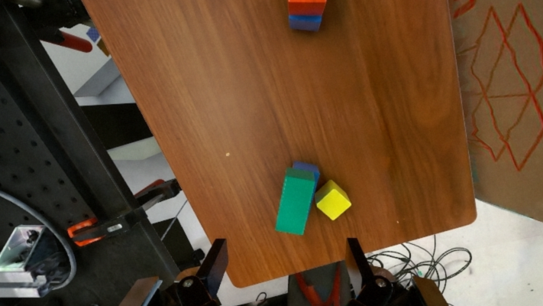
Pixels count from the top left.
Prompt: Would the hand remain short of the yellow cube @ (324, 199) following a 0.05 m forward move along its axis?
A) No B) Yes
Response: B

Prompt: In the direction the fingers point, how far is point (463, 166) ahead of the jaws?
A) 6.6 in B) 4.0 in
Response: B

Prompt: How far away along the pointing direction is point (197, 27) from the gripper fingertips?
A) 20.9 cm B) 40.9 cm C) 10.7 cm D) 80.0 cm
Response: C

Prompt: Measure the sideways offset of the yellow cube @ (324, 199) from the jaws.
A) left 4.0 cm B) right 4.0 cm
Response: B

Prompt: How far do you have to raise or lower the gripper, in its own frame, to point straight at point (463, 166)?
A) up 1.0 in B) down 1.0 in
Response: A

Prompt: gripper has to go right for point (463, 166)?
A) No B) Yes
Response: B

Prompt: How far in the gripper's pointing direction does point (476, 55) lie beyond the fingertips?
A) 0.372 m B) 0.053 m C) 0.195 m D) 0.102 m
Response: D

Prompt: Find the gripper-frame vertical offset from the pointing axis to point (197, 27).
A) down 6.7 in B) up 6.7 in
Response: B

